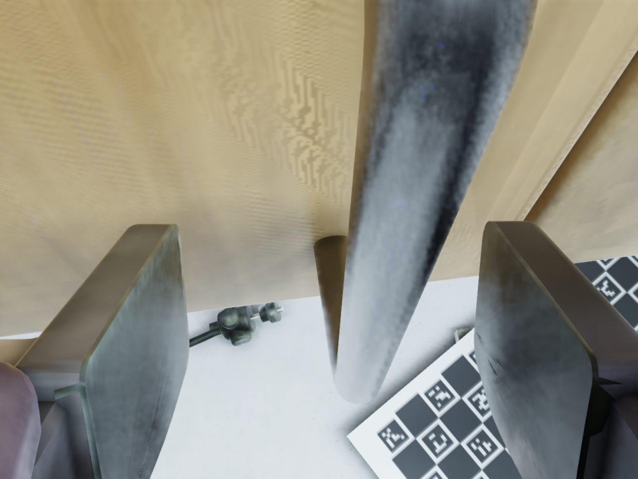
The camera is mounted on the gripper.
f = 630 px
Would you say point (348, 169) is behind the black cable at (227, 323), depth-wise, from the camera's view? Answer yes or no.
no
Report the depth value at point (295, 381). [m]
0.644 m
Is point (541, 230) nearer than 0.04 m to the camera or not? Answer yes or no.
no
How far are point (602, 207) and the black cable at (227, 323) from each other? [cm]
52.5 cm
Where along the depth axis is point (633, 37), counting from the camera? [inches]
3.2 in
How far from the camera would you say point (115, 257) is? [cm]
7.2 cm
